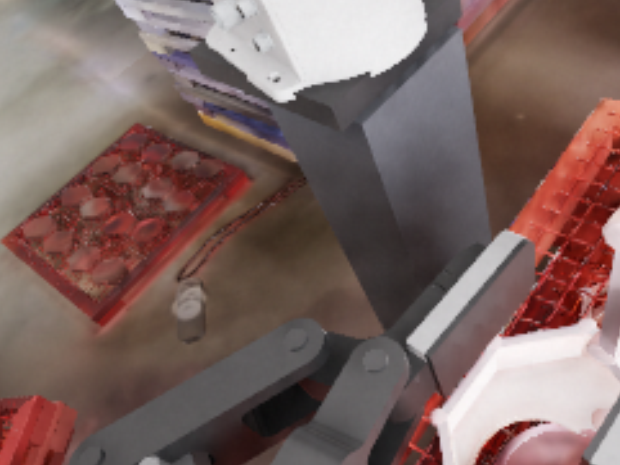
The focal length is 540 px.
- depth from camera for the spot at pixel x=366, y=150
Measure in centimeters.
- 48.7 cm
- I need to know: is the spot at pixel x=374, y=427 nearer the camera than the spot at pixel x=237, y=199 is?
- yes
- how far away is the spot at pixel x=572, y=350 from the camera in this shot
Measure in centimeters.
- 26.0 cm
- what depth is the spot at pixel x=83, y=389 at
Measure in centimeters.
- 149.1 cm
